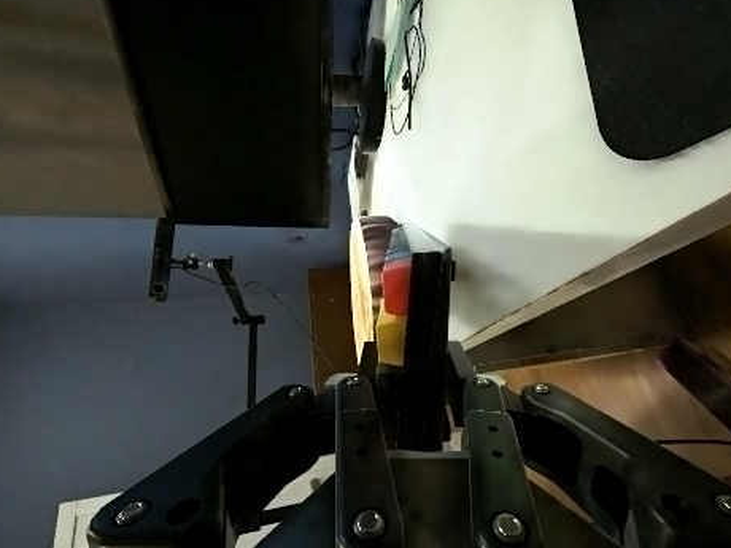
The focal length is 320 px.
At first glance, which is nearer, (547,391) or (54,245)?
(547,391)

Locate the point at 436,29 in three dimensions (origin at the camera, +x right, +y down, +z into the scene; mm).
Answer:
(90, -287, 413)

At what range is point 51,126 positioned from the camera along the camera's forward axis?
0.896 m

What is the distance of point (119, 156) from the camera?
1021 mm

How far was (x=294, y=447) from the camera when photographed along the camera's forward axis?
0.337ft

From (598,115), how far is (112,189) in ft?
4.280

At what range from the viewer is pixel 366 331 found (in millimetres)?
509

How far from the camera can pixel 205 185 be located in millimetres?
751

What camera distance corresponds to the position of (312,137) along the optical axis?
72.6 cm

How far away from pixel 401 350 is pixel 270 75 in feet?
2.274

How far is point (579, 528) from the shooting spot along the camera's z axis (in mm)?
55

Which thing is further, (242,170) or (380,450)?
(242,170)

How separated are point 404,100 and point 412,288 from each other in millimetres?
520

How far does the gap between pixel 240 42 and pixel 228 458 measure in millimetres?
724

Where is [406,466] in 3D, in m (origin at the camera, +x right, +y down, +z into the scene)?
(0.011, 0.047, 0.074)

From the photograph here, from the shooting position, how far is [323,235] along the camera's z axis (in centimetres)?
160.6

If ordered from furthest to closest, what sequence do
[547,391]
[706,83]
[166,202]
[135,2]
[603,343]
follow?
[166,202]
[603,343]
[135,2]
[706,83]
[547,391]
